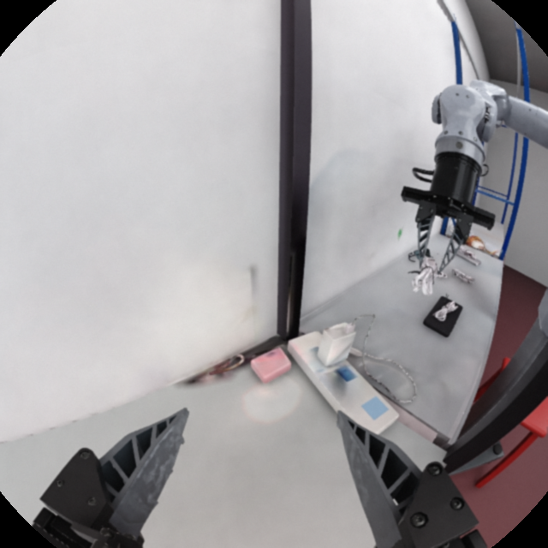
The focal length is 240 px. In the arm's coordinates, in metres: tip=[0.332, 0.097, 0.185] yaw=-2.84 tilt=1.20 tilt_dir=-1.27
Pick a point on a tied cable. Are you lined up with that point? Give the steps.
Tied cable: pixel (433, 269)
Where the gripper would land, going straight down: (267, 484)
Gap right in the image ≈ 0.206 m
Gap up in the image ≈ 0.165 m
Image right, in the arm's axes = (cos(yaw), sin(yaw)) = (cos(-2.84), sin(-2.84)) = (-0.955, -0.297)
Image up, in the arm's axes = (-sin(yaw), cos(yaw)) = (0.297, -0.955)
Move = gap right * image right + gap up * image up = 0.206 * (-0.955, -0.297) + 0.165 * (0.297, -0.955) = (-0.148, -0.219) m
New position = tip + move = (0.332, 0.097) + (-0.148, -0.219) = (0.184, -0.122) m
Length of the move = sqrt((-0.148)^2 + (-0.219)^2) = 0.264 m
Lined up (within 0.02 m)? 0.264 >= 0.02, so no
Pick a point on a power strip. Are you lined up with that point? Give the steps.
Power strip: pixel (367, 406)
Where the gripper would land, going straight down: (267, 484)
Gap right in the image ≈ 0.139 m
Gap up in the image ≈ 0.096 m
Image right, in the arm's axes = (cos(yaw), sin(yaw)) = (cos(-2.84), sin(-2.84)) = (-0.955, -0.297)
Image up, in the arm's axes = (-sin(yaw), cos(yaw)) = (0.297, -0.955)
Move = gap right * image right + gap up * image up = 0.139 * (-0.955, -0.297) + 0.096 * (0.297, -0.955) = (-0.104, -0.133) m
New position = tip + move = (0.332, 0.097) + (-0.104, -0.133) = (0.228, -0.036) m
Length of the move = sqrt((-0.104)^2 + (-0.133)^2) = 0.169 m
Lined up (within 0.02 m)? 0.169 >= 0.02, so no
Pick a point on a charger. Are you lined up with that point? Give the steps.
Charger: pixel (329, 352)
Where the gripper would land, going straight down: (267, 484)
Gap right in the image ≈ 0.090 m
Gap up in the image ≈ 0.177 m
Image right, in the arm's axes = (cos(yaw), sin(yaw)) = (cos(-2.84), sin(-2.84)) = (-0.955, -0.297)
Image up, in the arm's axes = (-sin(yaw), cos(yaw)) = (0.297, -0.955)
Move = gap right * image right + gap up * image up = 0.090 * (-0.955, -0.297) + 0.177 * (0.297, -0.955) = (-0.033, -0.196) m
New position = tip + move = (0.332, 0.097) + (-0.033, -0.196) = (0.299, -0.099) m
Length of the move = sqrt((-0.033)^2 + (-0.196)^2) = 0.199 m
Lined up (within 0.02 m)? 0.199 >= 0.02, so no
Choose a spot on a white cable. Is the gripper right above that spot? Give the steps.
White cable: pixel (360, 354)
Where the gripper would land, going straight down: (267, 484)
Gap right in the image ≈ 0.164 m
Gap up in the image ≈ 0.217 m
Image right, in the arm's axes = (cos(yaw), sin(yaw)) = (cos(-2.84), sin(-2.84)) = (-0.955, -0.297)
Image up, in the arm's axes = (-sin(yaw), cos(yaw)) = (0.297, -0.955)
Move = gap right * image right + gap up * image up = 0.164 * (-0.955, -0.297) + 0.217 * (0.297, -0.955) = (-0.092, -0.256) m
New position = tip + move = (0.332, 0.097) + (-0.092, -0.256) = (0.240, -0.159) m
Length of the move = sqrt((-0.092)^2 + (-0.256)^2) = 0.272 m
Lined up (within 0.02 m)? 0.272 >= 0.02, so no
